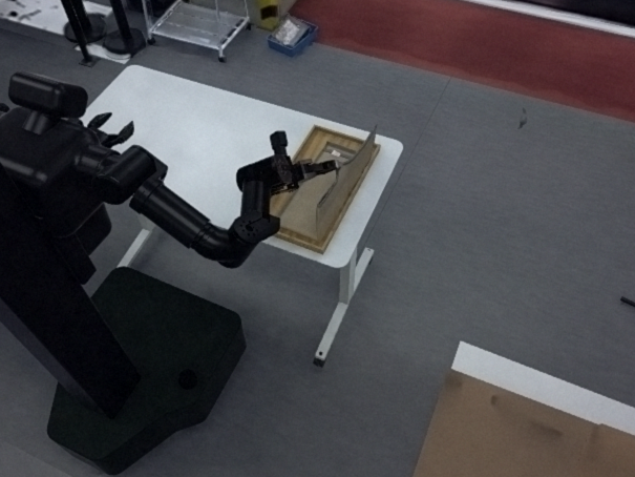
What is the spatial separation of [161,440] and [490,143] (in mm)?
2270

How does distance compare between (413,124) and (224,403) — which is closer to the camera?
(224,403)

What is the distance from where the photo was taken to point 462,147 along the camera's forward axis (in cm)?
319.9

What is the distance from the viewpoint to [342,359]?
2456 millimetres

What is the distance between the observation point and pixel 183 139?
2.132m

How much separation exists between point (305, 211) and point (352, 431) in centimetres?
93.8

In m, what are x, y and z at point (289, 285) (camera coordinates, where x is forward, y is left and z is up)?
(2.681, 0.131, -0.216)

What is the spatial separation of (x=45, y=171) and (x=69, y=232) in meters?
0.179

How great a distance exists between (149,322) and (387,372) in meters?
0.989

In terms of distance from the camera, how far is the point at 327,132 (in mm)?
2126

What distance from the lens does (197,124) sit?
7.141 ft

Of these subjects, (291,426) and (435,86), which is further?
(435,86)

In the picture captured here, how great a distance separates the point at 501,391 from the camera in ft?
7.744

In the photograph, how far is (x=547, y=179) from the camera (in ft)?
10.013

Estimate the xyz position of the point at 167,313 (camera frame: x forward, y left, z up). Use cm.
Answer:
(223.1, 58.0, -29.0)

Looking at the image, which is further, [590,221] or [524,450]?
[590,221]

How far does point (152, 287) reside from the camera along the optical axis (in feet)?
7.551
